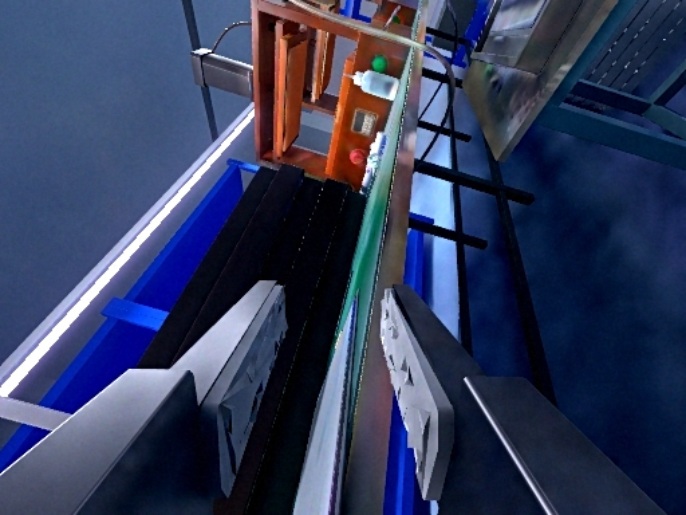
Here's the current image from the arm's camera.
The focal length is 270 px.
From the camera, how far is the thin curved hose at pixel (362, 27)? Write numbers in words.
Four hundred fifty-eight millimetres.
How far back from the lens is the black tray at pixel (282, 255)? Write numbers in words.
Three hundred ninety-five millimetres.
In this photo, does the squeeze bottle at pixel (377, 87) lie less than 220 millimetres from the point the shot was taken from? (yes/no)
No.
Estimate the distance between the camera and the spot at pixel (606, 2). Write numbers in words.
Three hundred twelve millimetres.
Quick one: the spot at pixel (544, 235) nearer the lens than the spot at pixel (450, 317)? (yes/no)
Yes.
